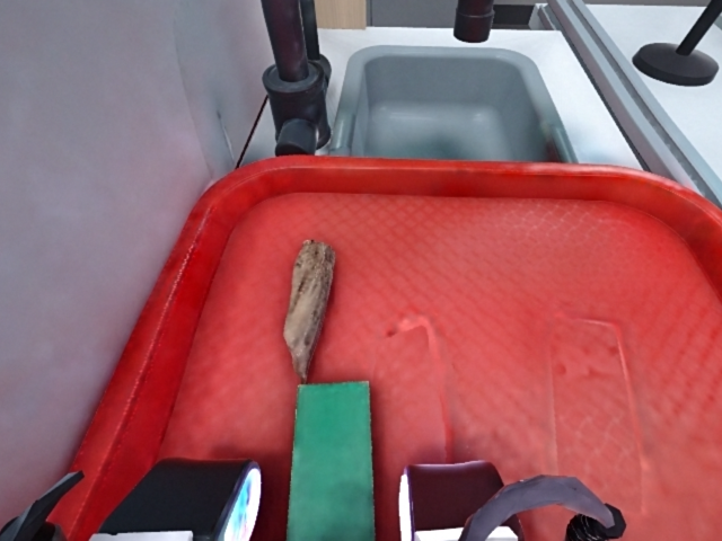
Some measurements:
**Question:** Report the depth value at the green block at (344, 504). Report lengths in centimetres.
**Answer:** 10.8 cm

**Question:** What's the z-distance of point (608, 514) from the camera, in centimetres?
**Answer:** 5.9 cm

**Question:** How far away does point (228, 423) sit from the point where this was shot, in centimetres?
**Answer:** 13.7 cm

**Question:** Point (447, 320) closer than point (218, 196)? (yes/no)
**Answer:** yes

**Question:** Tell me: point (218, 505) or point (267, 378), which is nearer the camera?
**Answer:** point (218, 505)

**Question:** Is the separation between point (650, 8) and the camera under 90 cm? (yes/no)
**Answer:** yes

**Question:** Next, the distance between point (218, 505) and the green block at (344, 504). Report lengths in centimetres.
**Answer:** 4.4 cm

